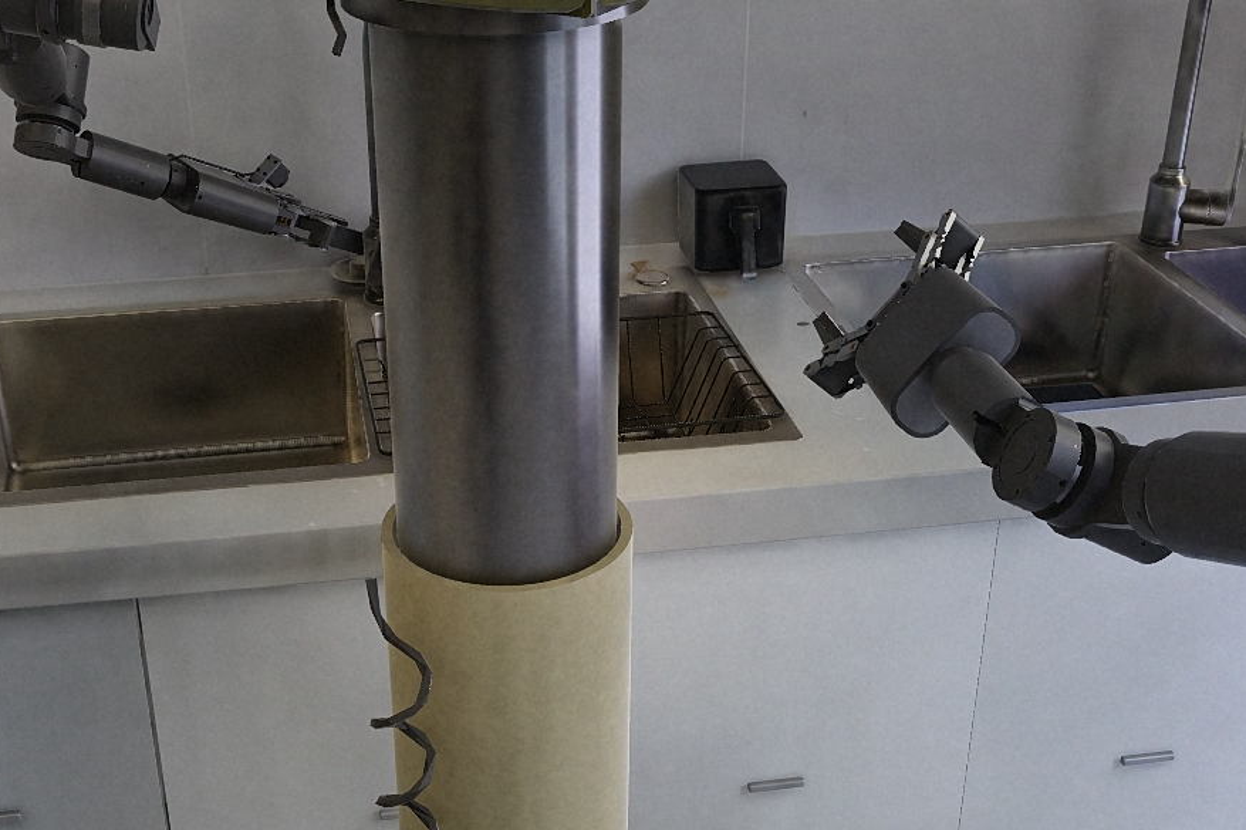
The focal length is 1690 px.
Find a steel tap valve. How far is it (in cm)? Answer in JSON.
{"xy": [1199, 199], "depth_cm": 187.6}
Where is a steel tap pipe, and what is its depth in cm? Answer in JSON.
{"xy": [1185, 64], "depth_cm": 181.8}
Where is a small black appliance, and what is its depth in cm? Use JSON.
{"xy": [743, 201], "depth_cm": 180.6}
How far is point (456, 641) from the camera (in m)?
1.008
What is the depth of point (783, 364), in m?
1.634
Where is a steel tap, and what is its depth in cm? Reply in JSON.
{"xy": [1164, 222], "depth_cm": 188.8}
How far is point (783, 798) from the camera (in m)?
1.600
